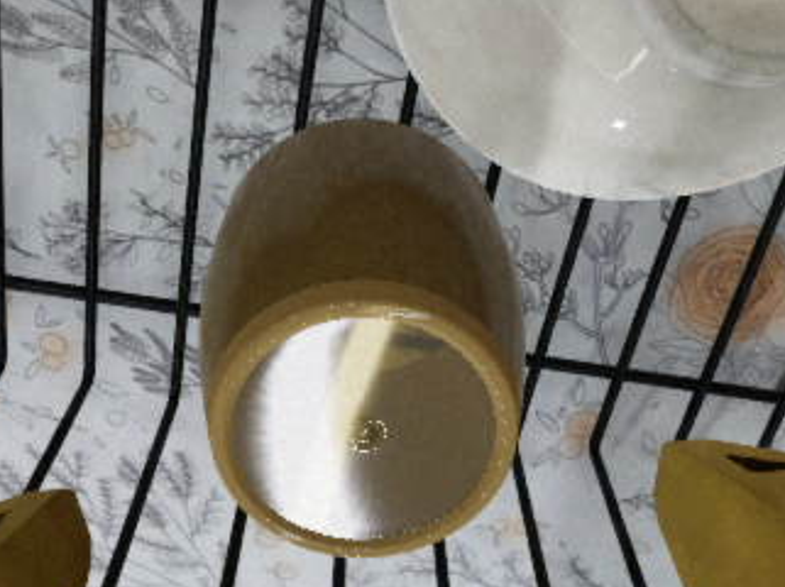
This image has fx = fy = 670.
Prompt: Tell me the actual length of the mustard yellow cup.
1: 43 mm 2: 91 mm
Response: 2

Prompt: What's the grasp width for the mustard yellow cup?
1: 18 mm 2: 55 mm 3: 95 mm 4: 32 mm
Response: 2

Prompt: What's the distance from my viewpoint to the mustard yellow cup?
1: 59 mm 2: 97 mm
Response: 2

